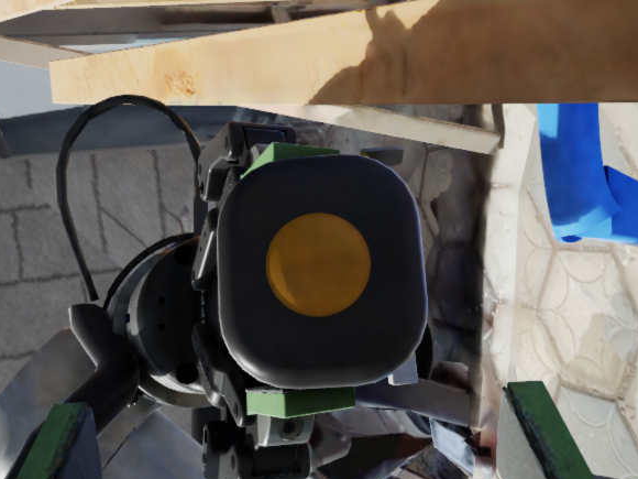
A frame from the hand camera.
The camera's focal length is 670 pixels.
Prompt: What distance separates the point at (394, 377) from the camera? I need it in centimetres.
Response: 34.6 centimetres.

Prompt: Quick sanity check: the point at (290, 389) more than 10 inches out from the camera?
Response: No.

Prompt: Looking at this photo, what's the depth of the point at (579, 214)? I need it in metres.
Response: 0.481 metres.

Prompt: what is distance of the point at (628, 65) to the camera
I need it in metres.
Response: 0.256 metres.

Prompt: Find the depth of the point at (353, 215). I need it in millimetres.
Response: 191 millimetres.

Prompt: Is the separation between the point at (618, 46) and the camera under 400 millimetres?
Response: Yes.

